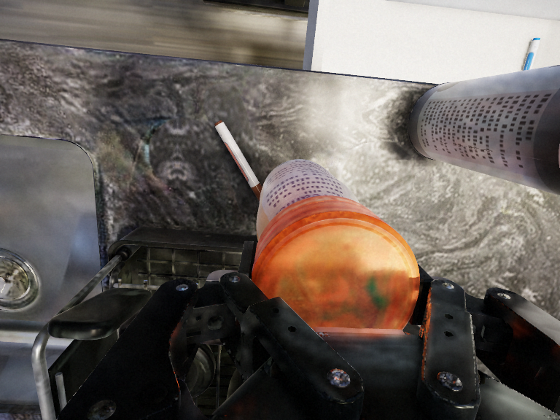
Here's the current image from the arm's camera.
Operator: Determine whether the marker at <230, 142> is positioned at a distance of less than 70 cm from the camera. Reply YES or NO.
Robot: YES
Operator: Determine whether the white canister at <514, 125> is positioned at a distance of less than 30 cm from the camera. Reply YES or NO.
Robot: YES
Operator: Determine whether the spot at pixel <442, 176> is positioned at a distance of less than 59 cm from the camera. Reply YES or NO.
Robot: YES
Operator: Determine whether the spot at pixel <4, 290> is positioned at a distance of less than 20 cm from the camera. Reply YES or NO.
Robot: NO
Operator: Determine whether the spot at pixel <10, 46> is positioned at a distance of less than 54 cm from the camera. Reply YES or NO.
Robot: YES
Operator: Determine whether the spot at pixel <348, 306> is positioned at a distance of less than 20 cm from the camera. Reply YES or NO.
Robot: YES
